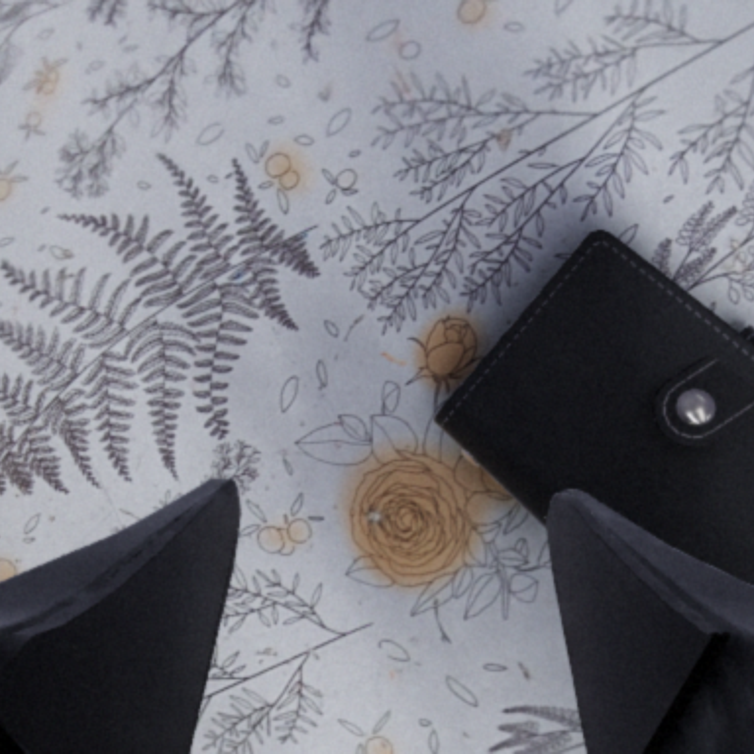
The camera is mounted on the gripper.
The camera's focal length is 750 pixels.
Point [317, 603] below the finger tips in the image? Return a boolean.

True

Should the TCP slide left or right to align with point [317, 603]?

left

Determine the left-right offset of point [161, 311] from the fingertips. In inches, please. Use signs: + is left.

3.2

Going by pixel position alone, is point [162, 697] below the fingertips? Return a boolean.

True

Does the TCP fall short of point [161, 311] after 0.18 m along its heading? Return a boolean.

False

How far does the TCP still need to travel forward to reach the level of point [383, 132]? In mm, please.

140

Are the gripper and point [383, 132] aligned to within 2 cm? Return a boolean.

True

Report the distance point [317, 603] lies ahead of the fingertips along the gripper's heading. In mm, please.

32

